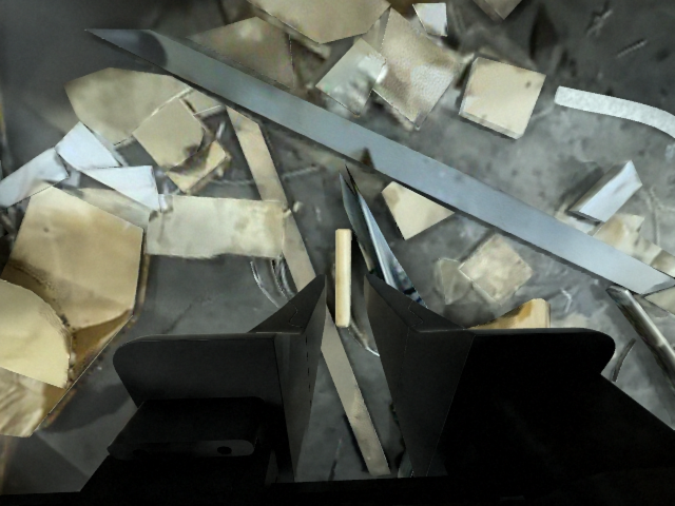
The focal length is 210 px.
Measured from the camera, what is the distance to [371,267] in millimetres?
143

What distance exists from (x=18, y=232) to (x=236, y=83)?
0.566ft

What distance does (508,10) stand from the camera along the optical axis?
0.418 ft

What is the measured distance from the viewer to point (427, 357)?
0.168 feet

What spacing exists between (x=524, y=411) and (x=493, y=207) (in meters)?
0.147

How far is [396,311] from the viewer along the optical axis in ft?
0.225

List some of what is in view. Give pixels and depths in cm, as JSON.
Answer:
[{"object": "flat blue-grey bar", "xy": [554, 238], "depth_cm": 14.8}, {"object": "white strip", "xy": [668, 119], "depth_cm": 14.3}, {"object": "long beige strip", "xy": [257, 144], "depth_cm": 13.3}, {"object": "white scrap", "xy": [78, 151], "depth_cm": 12.6}, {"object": "cream square block", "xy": [515, 90], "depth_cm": 13.3}, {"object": "short wooden stick", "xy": [346, 281], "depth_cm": 14.3}]

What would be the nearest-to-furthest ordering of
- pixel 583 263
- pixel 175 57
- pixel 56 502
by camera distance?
pixel 56 502 → pixel 175 57 → pixel 583 263

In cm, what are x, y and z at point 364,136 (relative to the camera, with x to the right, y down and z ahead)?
(1.8, -7.6, 13.4)

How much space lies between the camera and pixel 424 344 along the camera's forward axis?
0.052 m

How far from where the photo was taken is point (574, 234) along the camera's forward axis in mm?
148

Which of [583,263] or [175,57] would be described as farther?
[583,263]

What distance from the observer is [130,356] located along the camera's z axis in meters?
0.036

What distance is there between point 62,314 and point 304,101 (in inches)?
8.54

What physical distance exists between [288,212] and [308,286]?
2.67 inches

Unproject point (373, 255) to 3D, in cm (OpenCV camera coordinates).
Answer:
(2.5, 0.2, 14.2)

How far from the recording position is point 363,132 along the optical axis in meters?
0.134

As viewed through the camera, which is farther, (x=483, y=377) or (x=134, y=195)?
(x=134, y=195)
